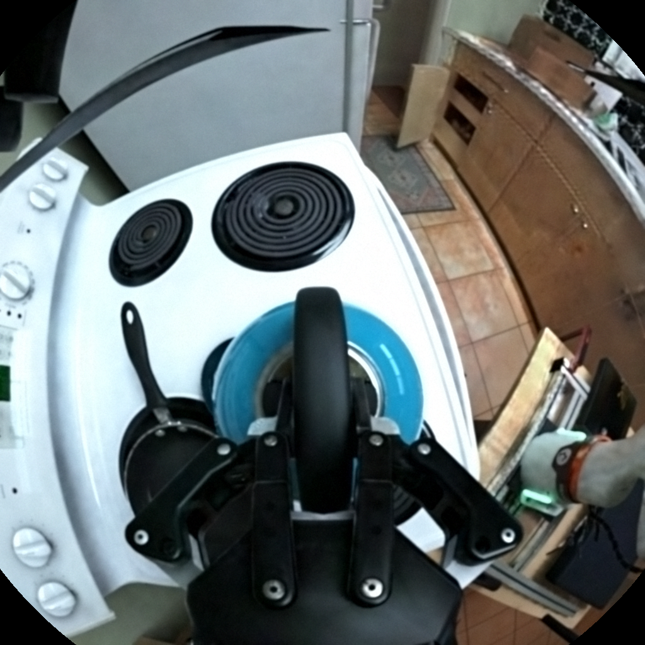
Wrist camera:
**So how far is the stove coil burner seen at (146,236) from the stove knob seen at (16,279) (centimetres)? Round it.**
25cm

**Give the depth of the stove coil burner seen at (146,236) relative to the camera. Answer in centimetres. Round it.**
42cm

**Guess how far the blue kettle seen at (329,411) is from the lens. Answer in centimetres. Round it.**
12cm

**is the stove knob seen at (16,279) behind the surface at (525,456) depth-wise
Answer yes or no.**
No

